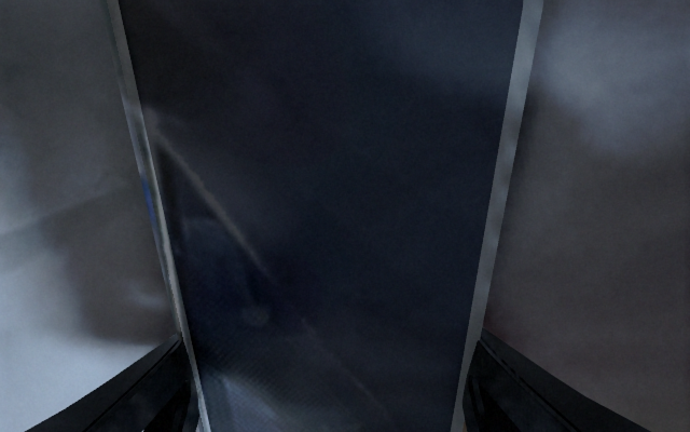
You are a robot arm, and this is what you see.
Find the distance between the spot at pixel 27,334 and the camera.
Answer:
roughly 10.7cm
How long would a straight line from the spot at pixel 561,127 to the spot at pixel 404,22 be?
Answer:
roughly 3.7cm
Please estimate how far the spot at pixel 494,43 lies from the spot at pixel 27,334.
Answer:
roughly 13.6cm
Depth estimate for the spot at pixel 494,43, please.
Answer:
roughly 6.4cm
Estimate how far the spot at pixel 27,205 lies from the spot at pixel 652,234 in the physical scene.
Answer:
roughly 14.9cm
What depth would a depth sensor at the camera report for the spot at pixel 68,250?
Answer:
roughly 10.4cm
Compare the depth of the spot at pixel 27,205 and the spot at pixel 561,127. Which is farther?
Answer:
the spot at pixel 27,205
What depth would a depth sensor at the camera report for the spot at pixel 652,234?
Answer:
roughly 7.6cm
